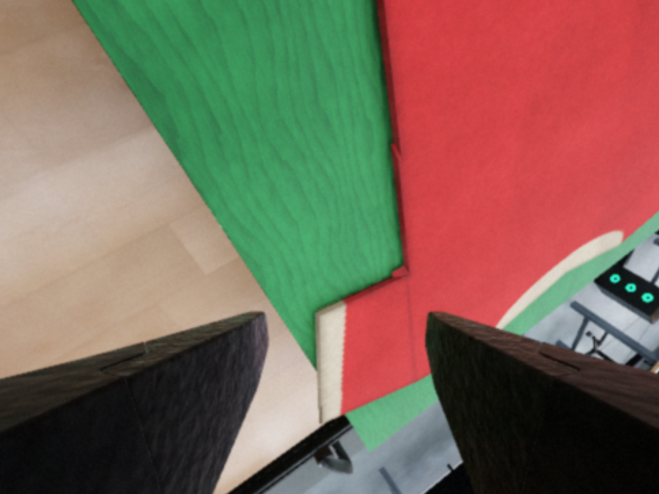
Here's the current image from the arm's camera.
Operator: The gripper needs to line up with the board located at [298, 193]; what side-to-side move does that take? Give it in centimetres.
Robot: Left 1.8 centimeters
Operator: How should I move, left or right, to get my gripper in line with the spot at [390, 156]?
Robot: Right
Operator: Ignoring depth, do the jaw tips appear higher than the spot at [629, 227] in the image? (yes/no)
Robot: No
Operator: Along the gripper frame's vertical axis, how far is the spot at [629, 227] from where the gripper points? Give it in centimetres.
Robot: Down 4.2 centimeters
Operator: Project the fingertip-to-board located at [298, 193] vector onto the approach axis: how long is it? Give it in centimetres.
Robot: 4.8 centimeters
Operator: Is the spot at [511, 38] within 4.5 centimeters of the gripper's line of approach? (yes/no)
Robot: No
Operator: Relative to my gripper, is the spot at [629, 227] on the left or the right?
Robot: Right
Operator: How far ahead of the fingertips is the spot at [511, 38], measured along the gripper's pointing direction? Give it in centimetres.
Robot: 7.7 centimeters
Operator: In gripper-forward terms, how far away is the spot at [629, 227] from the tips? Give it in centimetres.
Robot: 23.1 centimeters
